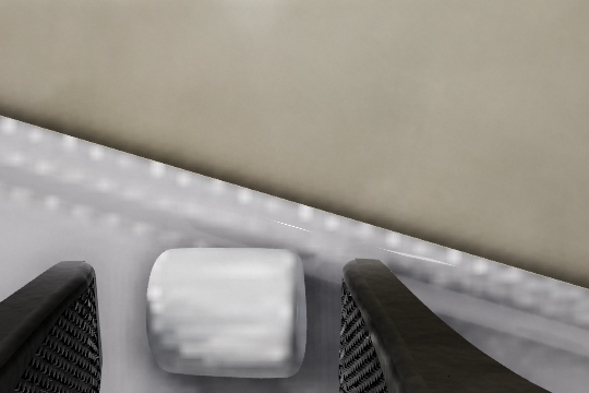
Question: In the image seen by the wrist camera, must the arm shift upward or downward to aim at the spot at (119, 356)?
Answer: down

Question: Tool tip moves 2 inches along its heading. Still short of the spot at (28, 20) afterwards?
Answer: no

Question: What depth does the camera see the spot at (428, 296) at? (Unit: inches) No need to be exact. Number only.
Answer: 5

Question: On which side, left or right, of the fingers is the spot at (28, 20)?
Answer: left

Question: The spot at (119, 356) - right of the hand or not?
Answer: no

